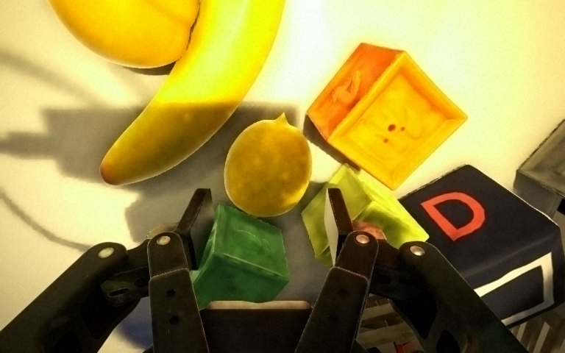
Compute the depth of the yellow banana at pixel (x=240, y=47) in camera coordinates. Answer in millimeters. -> approx. 131 mm
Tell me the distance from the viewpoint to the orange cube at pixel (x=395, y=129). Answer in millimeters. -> approx. 146 mm
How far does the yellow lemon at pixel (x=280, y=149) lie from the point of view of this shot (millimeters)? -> approx. 149 mm
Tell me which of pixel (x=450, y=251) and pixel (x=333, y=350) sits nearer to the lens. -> pixel (x=333, y=350)
